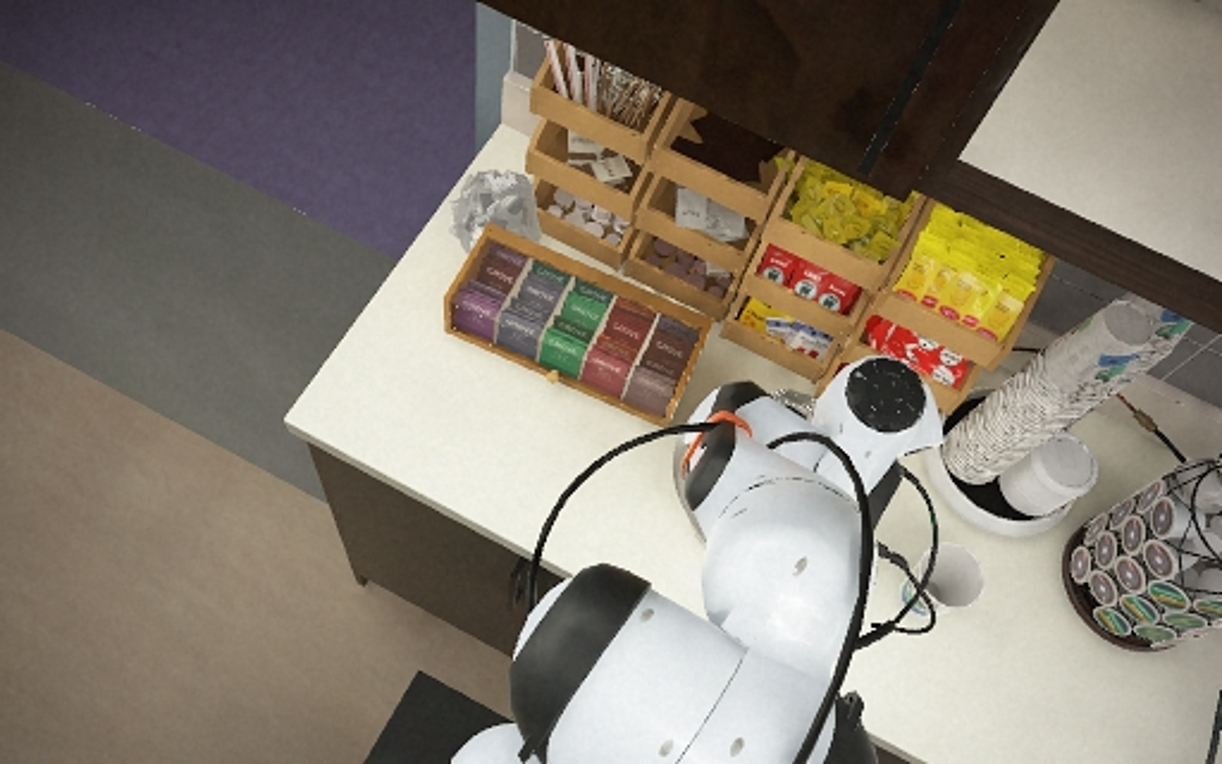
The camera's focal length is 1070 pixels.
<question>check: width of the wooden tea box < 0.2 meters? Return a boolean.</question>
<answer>true</answer>
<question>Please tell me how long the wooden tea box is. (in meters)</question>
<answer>0.35 meters</answer>
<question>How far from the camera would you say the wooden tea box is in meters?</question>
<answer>1.43 meters</answer>
